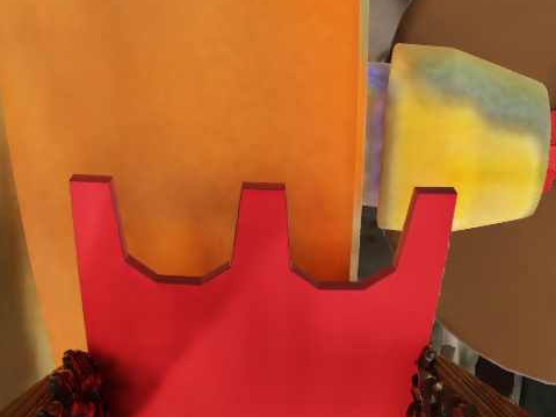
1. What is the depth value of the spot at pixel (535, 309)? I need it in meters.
0.335
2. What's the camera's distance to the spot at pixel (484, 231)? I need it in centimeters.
32.0
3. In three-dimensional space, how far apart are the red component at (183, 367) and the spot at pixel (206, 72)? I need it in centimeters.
4.5
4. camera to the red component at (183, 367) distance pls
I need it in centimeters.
8.9
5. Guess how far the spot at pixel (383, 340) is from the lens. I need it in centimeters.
8.7
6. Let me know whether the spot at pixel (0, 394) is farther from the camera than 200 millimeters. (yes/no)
no
